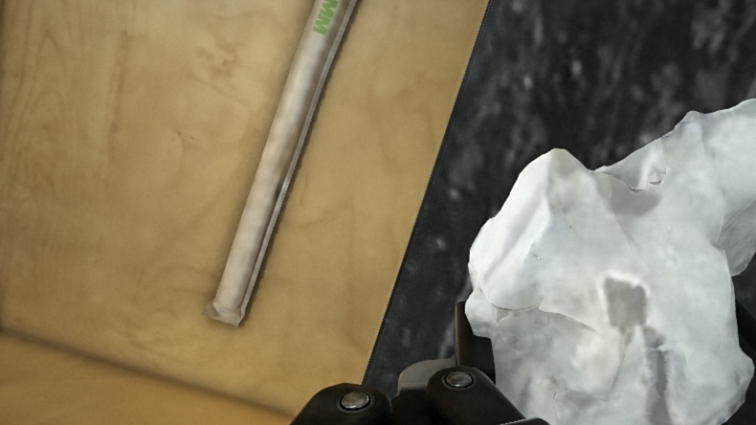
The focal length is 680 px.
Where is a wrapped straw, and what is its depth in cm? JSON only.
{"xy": [312, 55], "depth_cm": 32.9}
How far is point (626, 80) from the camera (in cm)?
19.9
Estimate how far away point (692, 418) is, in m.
0.139
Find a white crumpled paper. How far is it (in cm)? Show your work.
Position in the image: (612, 373)
Endpoints: (470, 249), (734, 299)
Size in pixels = √((734 − 470)² + (299 − 249)²) = 269 px
True size ≈ 5.1 cm
Distance from the camera = focal length × true size ÷ size in pixels = 680 × 5.1 ÷ 269 = 12.9 cm
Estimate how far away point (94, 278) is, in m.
0.388
